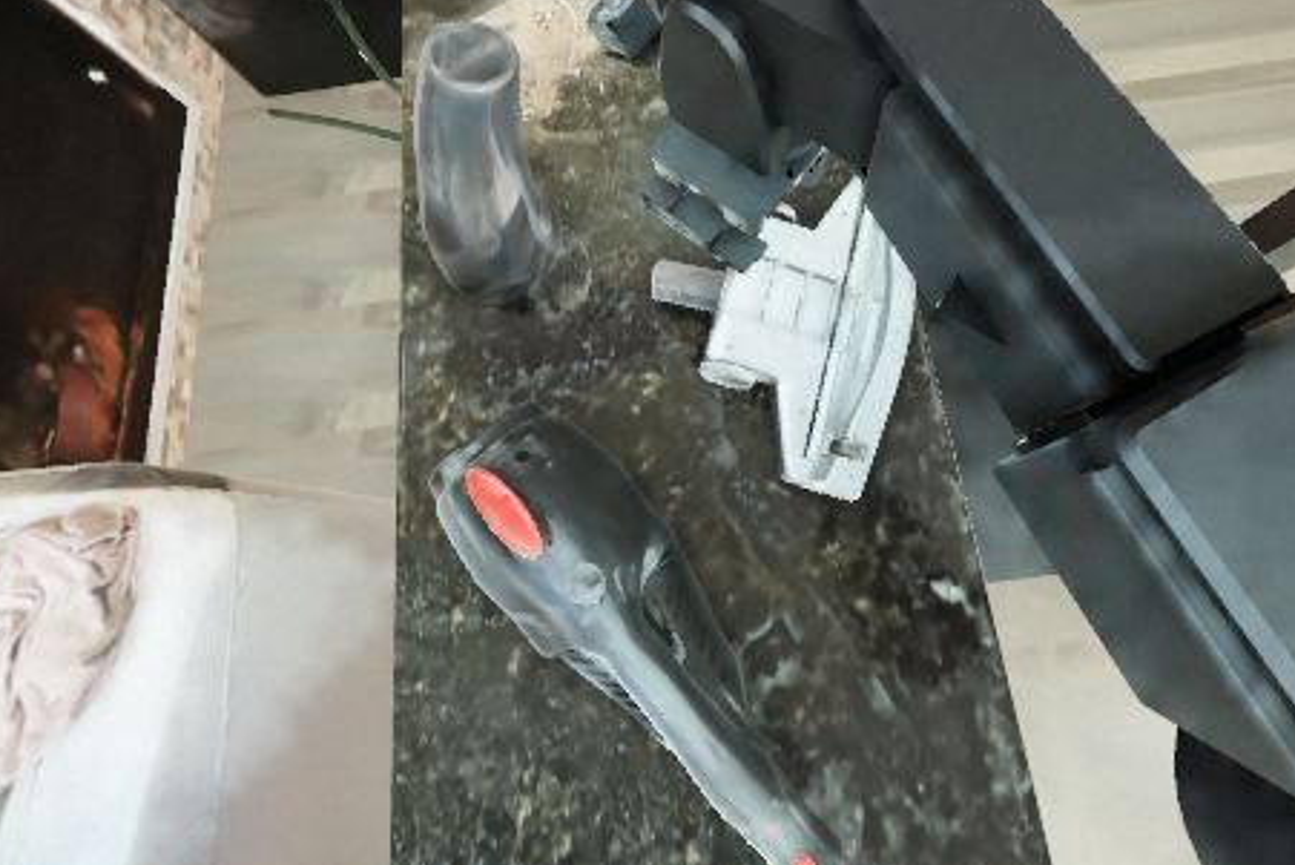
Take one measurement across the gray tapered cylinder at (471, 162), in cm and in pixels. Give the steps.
True size ~ 7.2 cm
Endpoints: (416, 177), (526, 149)
Size in pixels = sqrt((526 - 416)**2 + (177 - 149)**2) = 114 px
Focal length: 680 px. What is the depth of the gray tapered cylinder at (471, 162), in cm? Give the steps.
Distance = focal length * true size / size in pixels = 680 * 7.2 / 114 = 42.9 cm
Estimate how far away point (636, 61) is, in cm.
34.3
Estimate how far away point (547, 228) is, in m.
0.49
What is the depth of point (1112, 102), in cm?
17.6
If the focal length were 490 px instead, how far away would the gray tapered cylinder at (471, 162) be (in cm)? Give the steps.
Distance = focal length * true size / size in pixels = 490 * 7.2 / 114 = 30.9 cm
